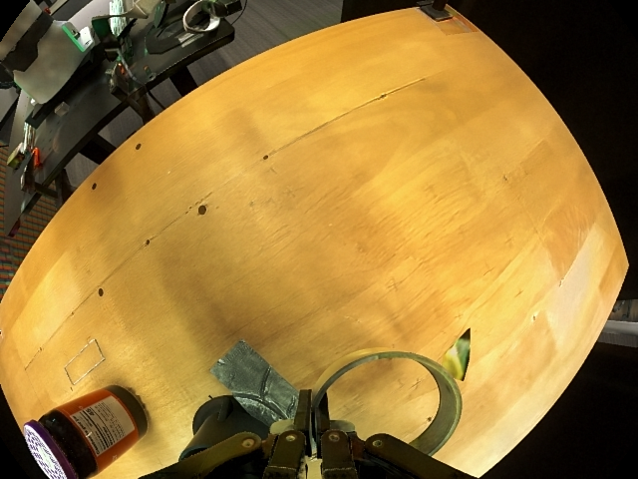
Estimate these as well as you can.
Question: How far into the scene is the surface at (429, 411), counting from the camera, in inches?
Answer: About 7.7in.

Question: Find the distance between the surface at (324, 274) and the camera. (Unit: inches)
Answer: About 8.6in.

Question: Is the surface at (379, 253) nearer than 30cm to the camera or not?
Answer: Yes.

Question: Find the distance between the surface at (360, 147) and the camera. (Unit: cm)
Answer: About 23.7cm.

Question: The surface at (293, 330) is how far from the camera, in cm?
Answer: About 21.0cm.

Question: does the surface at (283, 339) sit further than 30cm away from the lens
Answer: No.

